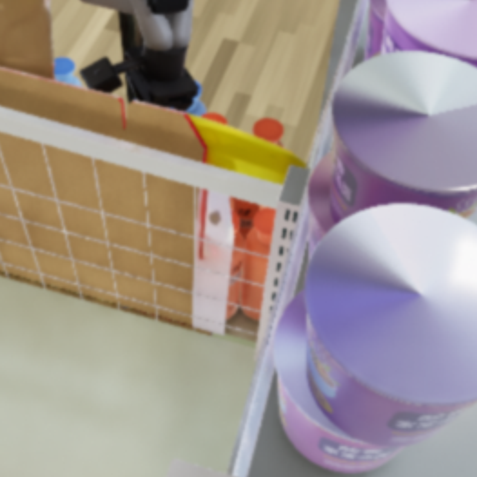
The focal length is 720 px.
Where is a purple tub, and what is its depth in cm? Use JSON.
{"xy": [389, 352], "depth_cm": 40.1}
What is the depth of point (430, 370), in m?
0.40
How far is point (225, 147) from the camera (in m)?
0.83
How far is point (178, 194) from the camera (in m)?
0.90
